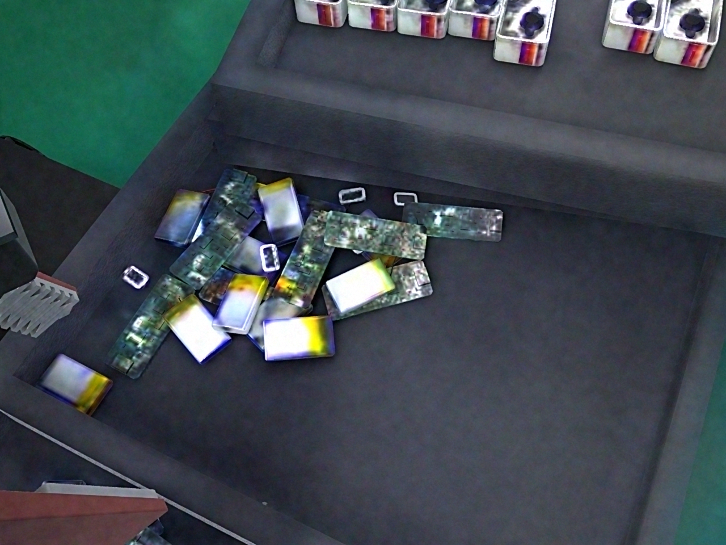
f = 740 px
Which of the spot at pixel 32,158 or the spot at pixel 312,416 is the shorter distance from the camera?
A. the spot at pixel 32,158 B. the spot at pixel 312,416
B

Judging from the image, how far is the board at 477,220 from the housing at 515,41?
A. 0.029 meters B. 0.016 meters C. 0.051 meters D. 0.090 meters
D

The housing at 515,41 further away than the board at 477,220?
A. No B. Yes
A

